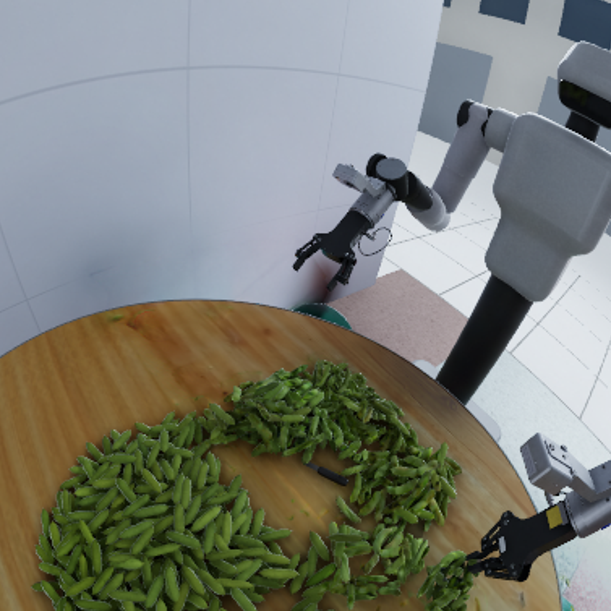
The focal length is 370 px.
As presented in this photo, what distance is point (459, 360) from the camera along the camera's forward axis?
95.1 cm

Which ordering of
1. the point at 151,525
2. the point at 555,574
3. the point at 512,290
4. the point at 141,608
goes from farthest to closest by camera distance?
1. the point at 512,290
2. the point at 555,574
3. the point at 151,525
4. the point at 141,608

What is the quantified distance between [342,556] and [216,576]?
156mm

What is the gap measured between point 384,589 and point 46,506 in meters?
0.478

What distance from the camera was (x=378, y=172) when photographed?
26.60 inches

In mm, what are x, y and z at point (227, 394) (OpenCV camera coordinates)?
(-127, 145, 582)

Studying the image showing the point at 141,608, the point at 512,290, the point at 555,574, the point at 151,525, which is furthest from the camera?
the point at 512,290

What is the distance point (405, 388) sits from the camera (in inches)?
25.75

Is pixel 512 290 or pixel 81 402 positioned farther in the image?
pixel 512 290

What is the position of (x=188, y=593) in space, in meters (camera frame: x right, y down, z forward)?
(-0.126, 0.318, 0.306)

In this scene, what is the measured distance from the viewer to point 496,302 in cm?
81.6

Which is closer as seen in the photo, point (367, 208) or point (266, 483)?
point (266, 483)

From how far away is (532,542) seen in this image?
29.8cm

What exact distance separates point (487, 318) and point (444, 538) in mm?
569

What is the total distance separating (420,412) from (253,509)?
338 mm

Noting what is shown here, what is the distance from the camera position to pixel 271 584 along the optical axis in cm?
34.5

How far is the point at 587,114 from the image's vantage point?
49.6 cm

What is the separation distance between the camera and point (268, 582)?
34.4cm

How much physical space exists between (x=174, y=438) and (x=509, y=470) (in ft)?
1.872

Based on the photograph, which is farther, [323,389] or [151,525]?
[323,389]

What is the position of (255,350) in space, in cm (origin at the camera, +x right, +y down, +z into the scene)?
(-9.2, 8.3, 67.0)

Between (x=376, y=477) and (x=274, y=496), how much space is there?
0.488 ft

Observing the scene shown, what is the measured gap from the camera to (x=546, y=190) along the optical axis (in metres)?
0.612
